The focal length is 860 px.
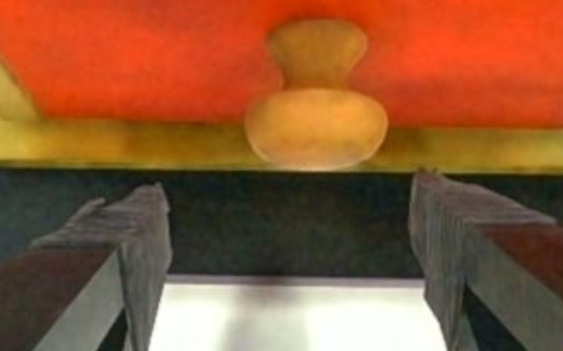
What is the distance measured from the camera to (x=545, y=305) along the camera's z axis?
0.094 meters

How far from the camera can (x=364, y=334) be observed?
0.603 feet

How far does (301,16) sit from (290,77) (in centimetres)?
1.0

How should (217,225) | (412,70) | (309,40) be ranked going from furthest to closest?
(217,225) → (412,70) → (309,40)

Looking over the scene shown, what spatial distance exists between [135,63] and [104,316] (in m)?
0.064

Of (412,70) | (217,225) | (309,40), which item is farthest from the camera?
(217,225)

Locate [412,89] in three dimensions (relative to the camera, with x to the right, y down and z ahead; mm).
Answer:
(26, -17, 170)

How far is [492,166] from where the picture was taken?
192 millimetres

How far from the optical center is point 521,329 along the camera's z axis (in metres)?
0.102

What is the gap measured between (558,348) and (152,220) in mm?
63

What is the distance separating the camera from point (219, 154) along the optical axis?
0.190 m

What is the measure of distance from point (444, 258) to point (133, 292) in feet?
0.147

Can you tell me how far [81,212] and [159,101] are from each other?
0.059 metres

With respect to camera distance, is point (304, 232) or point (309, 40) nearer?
point (309, 40)

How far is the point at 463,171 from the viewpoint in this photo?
19.6 cm

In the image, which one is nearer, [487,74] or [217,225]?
[487,74]

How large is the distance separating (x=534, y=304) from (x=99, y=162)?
117mm

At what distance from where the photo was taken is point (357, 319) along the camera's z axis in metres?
0.184

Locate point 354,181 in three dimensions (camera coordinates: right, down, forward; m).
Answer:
(0.017, 0.001, 0.197)

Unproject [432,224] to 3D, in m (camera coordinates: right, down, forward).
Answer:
(0.023, 0.007, 0.129)

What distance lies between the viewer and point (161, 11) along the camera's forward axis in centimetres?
13.8

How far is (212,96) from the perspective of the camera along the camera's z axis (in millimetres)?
176
